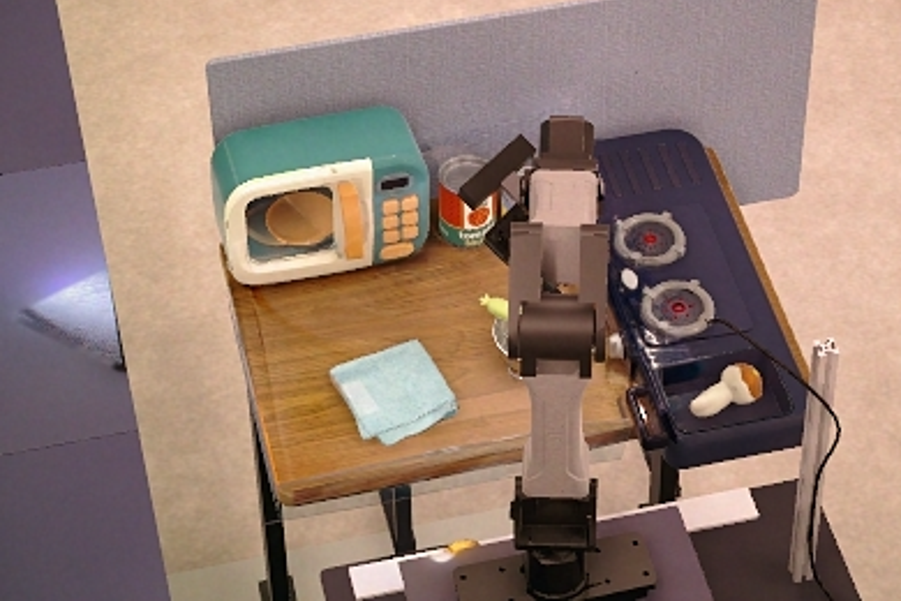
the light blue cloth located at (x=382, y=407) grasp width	11 centimeters
